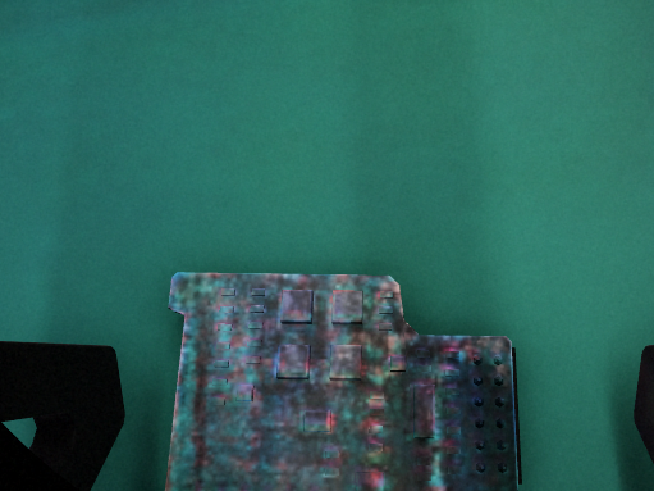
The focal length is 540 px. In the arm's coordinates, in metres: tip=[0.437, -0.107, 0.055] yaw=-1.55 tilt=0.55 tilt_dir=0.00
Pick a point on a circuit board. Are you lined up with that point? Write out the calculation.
Circuit board: pixel (305, 357)
Going straight down, the gripper lands at: (379, 389)
Error right in the image ≈ -0.015 m
Error up in the image ≈ 0.006 m
Image right, in the arm's axes = (cos(yaw), sin(yaw)) = (cos(-1.55), sin(-1.55)) = (0.021, -1.000)
Image up, in the arm's axes = (-sin(yaw), cos(yaw)) = (1.000, 0.021)
Move = error right * image right + error up * image up = -0.015 * (0.021, -1.000) + 0.006 * (1.000, 0.021) = (0.006, 0.015) m
Target = tip + move = (0.437, -0.107) + (0.006, 0.015) = (0.443, -0.092) m
Distance to move = sqrt(0.006^2 + 0.015^2) = 0.016 m
Lined up (within 0.02 m)? 0.016 < 0.02, so yes
